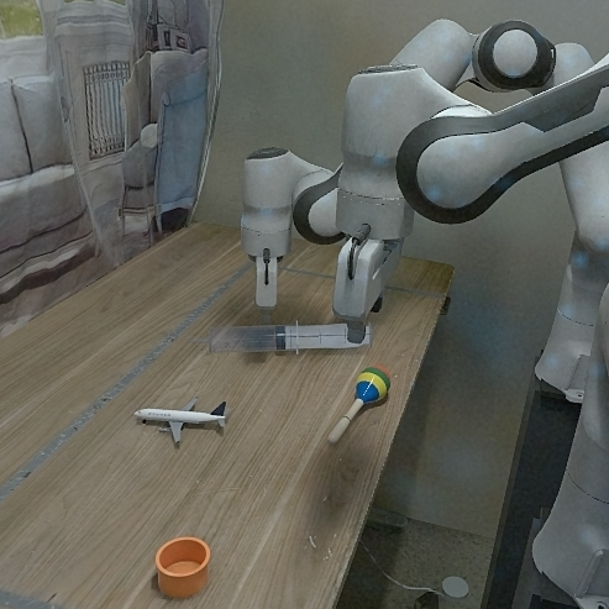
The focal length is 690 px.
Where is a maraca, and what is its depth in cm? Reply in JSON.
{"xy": [378, 382], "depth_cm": 118.0}
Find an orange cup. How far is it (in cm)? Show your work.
Location: (174, 568)
Edge pixels: (182, 537), (182, 597)
Apparent span = 597 - 537 = 60 px
Actual span: about 6.7 cm
Depth = focal length * actual span / apparent span = 690 * 6.7 / 60 = 77.0 cm
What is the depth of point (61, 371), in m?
1.190
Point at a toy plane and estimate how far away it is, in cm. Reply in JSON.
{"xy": [164, 415], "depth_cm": 107.1}
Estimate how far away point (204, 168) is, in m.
1.849
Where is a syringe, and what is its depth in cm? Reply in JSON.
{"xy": [220, 335], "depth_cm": 127.6}
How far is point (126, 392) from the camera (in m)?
1.154
